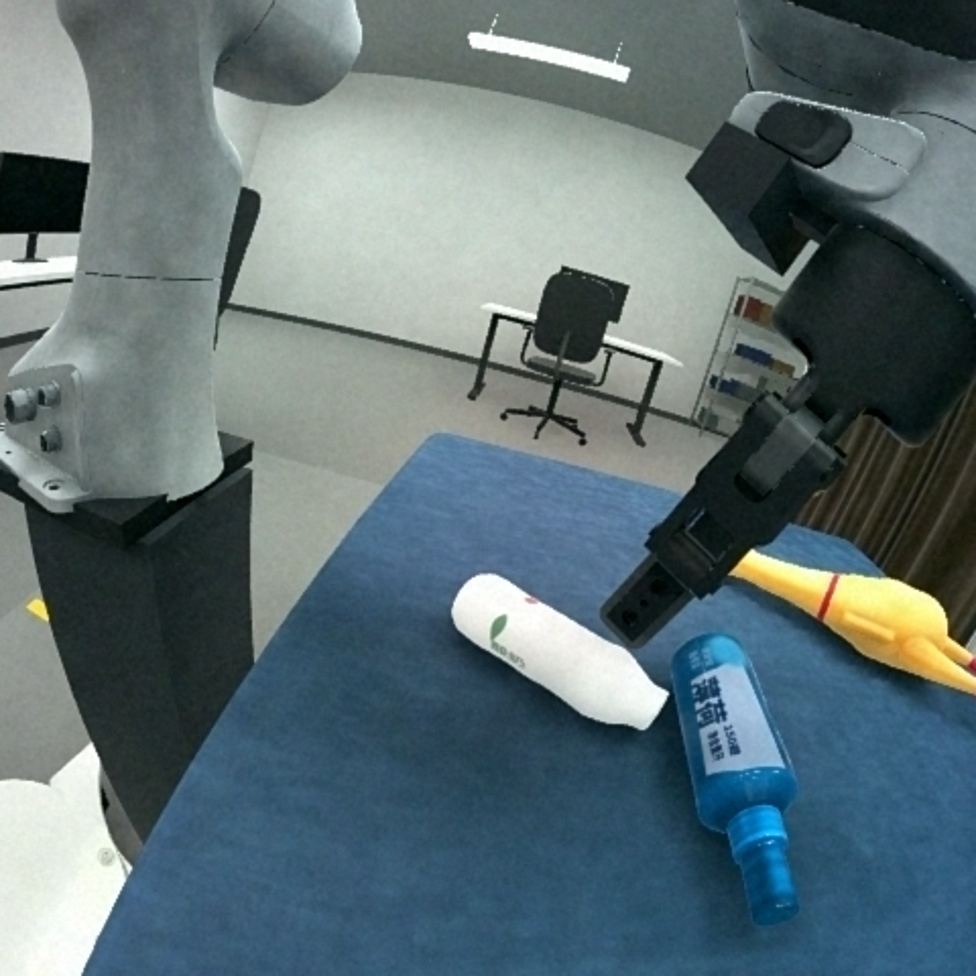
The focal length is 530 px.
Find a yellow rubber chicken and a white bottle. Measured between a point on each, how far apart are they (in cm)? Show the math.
Yellow rubber chicken: at (895, 633), depth ≈ 34.0 cm
White bottle: at (582, 672), depth ≈ 23.7 cm
Offset in the image plane ≈ 25.1 cm
Depth offset = 34.0 − 23.7 = 10.3 cm
Distance = √(offset in the image plane² + depth offset²) = √(25.1² + 10.3²) = 27.1 cm
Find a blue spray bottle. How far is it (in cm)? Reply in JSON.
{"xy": [735, 708], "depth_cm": 21.4}
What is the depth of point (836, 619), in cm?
37.3
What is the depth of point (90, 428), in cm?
22.6
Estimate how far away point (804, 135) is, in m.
0.134
